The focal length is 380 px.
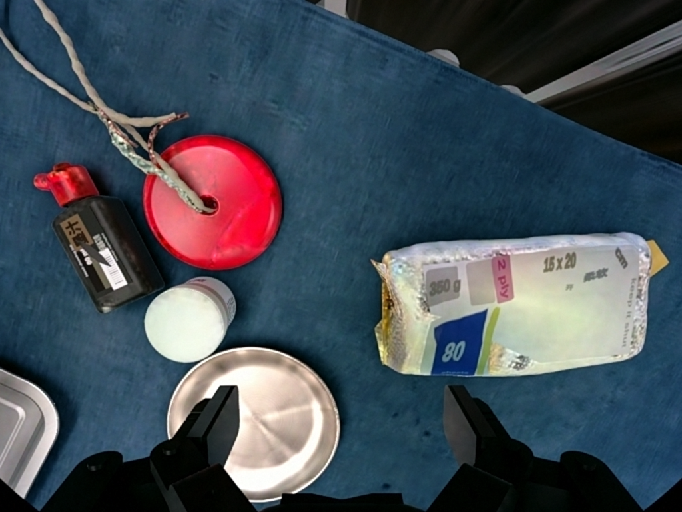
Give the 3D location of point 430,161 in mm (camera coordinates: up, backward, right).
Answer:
(72, -291, 68)

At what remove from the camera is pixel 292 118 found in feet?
0.93

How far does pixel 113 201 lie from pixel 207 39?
132 millimetres

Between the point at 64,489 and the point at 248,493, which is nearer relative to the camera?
the point at 64,489

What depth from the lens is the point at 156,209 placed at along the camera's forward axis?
270mm

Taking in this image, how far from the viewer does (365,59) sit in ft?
0.91

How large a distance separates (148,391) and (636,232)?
1.366 feet

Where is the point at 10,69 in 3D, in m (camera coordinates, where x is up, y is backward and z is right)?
(0.132, -0.270, -0.233)

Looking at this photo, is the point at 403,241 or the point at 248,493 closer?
the point at 403,241

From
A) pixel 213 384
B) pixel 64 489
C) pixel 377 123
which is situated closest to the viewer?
pixel 64 489

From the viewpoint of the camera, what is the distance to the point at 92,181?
0.27 meters

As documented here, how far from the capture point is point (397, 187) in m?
0.29

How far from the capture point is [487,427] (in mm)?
126

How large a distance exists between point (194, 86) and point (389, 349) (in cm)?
23.6

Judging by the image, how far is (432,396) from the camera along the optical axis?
1.063 ft

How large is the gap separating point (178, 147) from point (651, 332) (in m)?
0.40

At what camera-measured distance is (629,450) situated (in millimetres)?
340
